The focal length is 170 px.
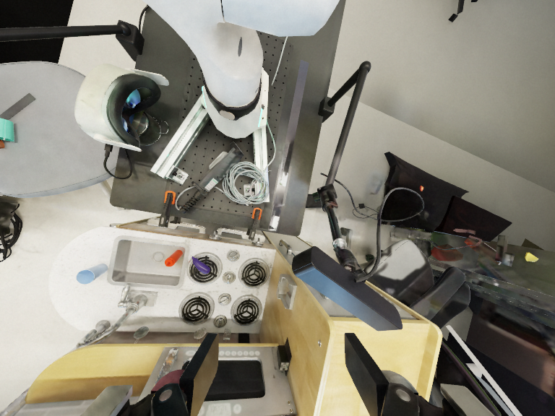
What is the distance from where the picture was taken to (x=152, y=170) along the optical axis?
1.495 feet

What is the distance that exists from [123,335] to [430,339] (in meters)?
0.956

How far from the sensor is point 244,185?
54.3 centimetres

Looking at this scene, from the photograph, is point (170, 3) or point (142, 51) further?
point (142, 51)

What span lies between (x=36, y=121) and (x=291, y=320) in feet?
3.720

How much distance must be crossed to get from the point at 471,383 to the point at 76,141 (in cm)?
145.6

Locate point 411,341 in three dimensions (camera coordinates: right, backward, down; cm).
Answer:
(29.9, -37.2, 29.7)

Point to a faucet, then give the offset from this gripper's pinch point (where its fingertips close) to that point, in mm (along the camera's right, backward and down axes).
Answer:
[113, 328], offset (-474, -352, 254)

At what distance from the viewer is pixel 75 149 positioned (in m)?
0.645

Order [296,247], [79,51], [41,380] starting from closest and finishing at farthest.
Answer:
1. [41,380]
2. [296,247]
3. [79,51]

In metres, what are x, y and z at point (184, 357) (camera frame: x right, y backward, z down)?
(-0.234, -0.421, 0.377)

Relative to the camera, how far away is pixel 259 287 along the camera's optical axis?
2.386 ft

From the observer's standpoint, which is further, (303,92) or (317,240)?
(317,240)

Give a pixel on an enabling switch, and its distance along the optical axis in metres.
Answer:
[218,169], 0.490 metres

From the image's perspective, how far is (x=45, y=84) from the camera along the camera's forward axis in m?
0.614

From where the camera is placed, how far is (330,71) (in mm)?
610

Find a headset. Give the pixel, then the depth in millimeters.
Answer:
(107, 108), 339 millimeters

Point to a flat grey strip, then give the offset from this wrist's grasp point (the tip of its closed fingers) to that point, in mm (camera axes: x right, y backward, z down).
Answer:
[26, 100], offset (-914, -479, -483)

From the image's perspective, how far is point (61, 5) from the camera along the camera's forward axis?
95.1cm

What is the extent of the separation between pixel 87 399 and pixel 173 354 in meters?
0.252

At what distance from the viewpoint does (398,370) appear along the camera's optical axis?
368mm

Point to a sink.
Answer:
(138, 265)
